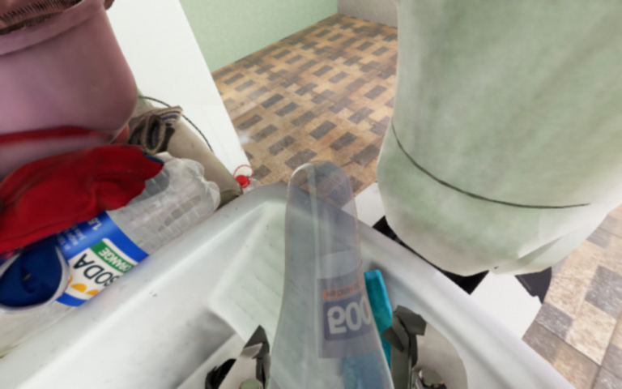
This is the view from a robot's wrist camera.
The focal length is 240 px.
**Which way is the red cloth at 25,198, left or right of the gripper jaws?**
Pretty sure it's left.

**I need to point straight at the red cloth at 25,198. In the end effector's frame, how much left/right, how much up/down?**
Go 10.3 in to the left and 3.0 in up.

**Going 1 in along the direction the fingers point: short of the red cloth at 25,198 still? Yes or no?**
Yes.

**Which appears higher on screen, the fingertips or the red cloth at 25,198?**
The red cloth at 25,198 is higher in the camera image.

